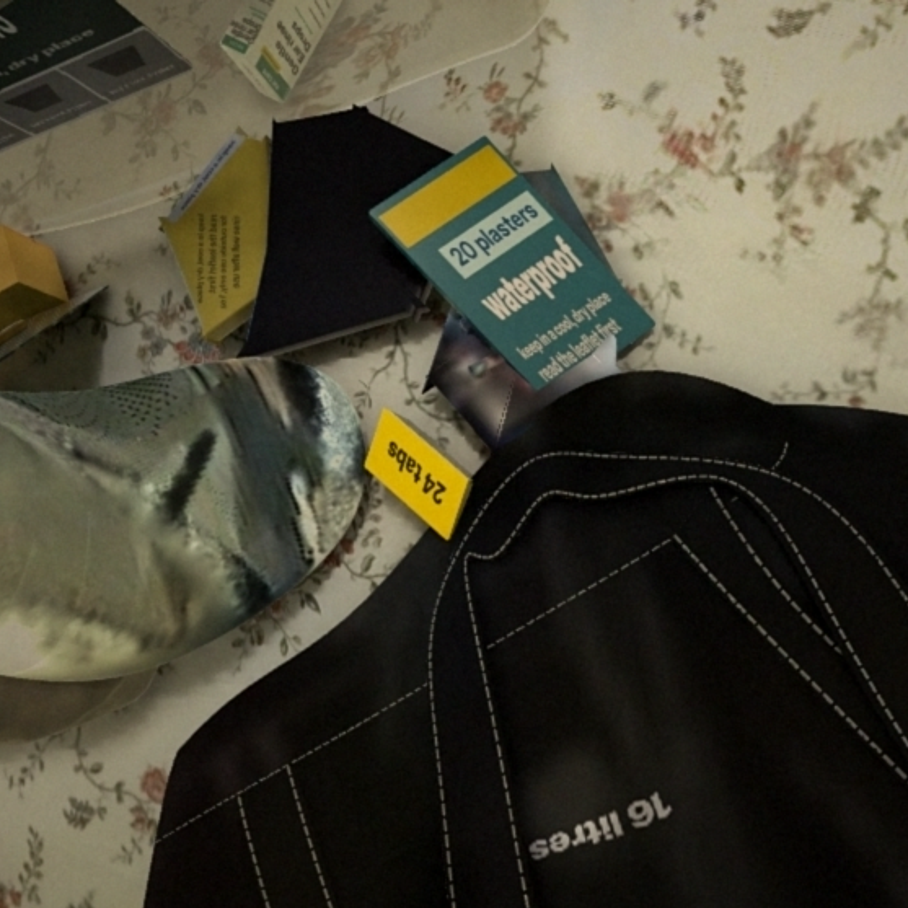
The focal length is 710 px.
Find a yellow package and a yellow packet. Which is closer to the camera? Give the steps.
Yellow package: at (395, 463), depth ≈ 37.5 cm
Yellow packet: at (225, 201), depth ≈ 44.2 cm
Comparison: 37.5 < 44.2
Answer: yellow package
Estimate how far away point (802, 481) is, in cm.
30.9
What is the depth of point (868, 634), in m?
0.25
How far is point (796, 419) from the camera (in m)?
0.34
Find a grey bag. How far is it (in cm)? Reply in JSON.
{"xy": [43, 607], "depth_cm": 30.8}
